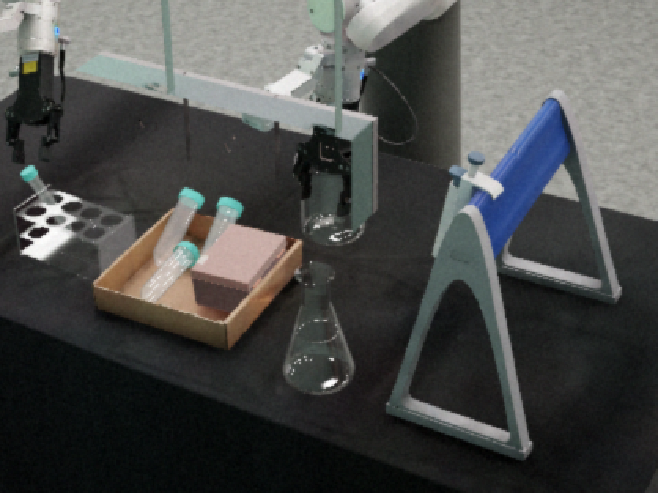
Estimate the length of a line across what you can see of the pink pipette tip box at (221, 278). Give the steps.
Real span ≈ 13.2 cm
Edges: (198, 304), (265, 231)
Apparent span = √((265 − 198)² + (304 − 231)²) = 99 px
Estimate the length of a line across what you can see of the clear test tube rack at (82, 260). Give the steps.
Real span ≈ 9.8 cm
Edges: (59, 267), (83, 200)
Apparent span = √((83 − 59)² + (267 − 200)²) = 71 px
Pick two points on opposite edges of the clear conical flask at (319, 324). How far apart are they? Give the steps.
Real span ≈ 15.6 cm
Edges: (319, 261), (319, 394)
Apparent span = 394 − 261 = 133 px
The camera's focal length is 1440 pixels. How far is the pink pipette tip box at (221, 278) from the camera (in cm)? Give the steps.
Distance from the camera = focal length × real span ÷ apparent span = 1440 × 13.2 ÷ 99 = 192.0 cm
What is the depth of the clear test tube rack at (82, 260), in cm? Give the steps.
Distance from the camera = focal length × real span ÷ apparent span = 1440 × 9.8 ÷ 71 = 198.8 cm
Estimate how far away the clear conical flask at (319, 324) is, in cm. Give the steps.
Distance from the camera = focal length × real span ÷ apparent span = 1440 × 15.6 ÷ 133 = 168.9 cm
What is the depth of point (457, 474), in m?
1.548
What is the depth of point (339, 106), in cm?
106.1
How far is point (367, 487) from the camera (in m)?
1.608
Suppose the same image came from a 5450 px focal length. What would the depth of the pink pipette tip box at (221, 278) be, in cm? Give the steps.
Distance from the camera = focal length × real span ÷ apparent span = 5450 × 13.2 ÷ 99 = 726.7 cm
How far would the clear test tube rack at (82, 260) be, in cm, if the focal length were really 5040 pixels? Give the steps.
Distance from the camera = focal length × real span ÷ apparent span = 5040 × 9.8 ÷ 71 = 695.7 cm
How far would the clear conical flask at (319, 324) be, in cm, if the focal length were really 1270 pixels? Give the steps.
Distance from the camera = focal length × real span ÷ apparent span = 1270 × 15.6 ÷ 133 = 149.0 cm
